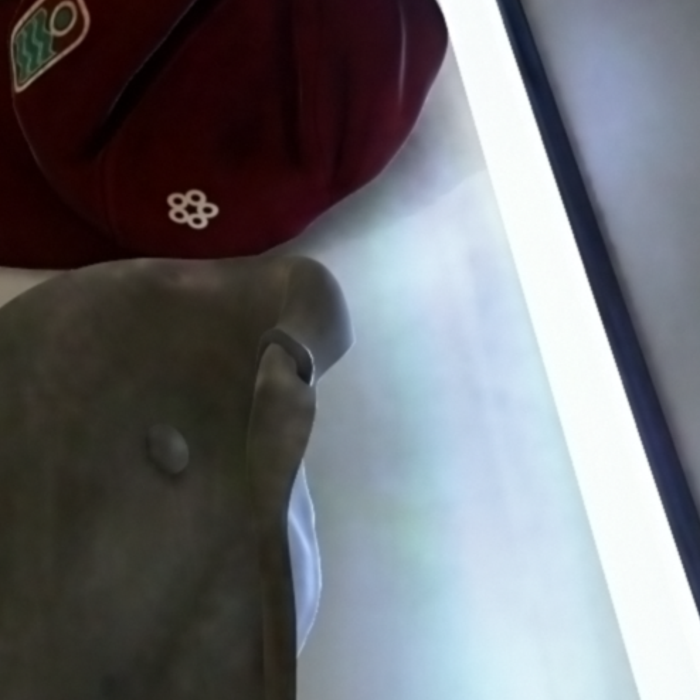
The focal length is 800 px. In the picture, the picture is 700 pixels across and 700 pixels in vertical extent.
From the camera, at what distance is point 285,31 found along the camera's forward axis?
37.6 centimetres

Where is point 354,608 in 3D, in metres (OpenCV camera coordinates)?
(0.002, 0.104, 0.320)

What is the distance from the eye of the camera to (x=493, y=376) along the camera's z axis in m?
0.376

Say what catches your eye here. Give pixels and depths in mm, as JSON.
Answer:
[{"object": "red cap", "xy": [149, 126], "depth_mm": 362}]

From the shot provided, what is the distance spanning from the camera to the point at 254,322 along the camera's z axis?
9.91 inches

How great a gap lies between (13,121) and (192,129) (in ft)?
0.361

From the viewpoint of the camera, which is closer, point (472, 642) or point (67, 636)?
point (67, 636)

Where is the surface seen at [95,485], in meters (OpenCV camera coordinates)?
(-0.063, 0.034, 0.196)

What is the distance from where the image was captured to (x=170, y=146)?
36.2 centimetres

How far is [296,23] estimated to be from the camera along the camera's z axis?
0.372 m

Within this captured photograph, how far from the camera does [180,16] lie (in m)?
0.355

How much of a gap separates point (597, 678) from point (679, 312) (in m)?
0.146

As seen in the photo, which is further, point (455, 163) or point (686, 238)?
point (455, 163)

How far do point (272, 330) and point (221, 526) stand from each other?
6.4 centimetres

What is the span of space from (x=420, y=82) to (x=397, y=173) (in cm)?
5.2

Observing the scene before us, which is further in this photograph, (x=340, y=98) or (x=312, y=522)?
(x=340, y=98)

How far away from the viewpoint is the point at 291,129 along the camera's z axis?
38.3 centimetres

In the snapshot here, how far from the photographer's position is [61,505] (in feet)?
0.613
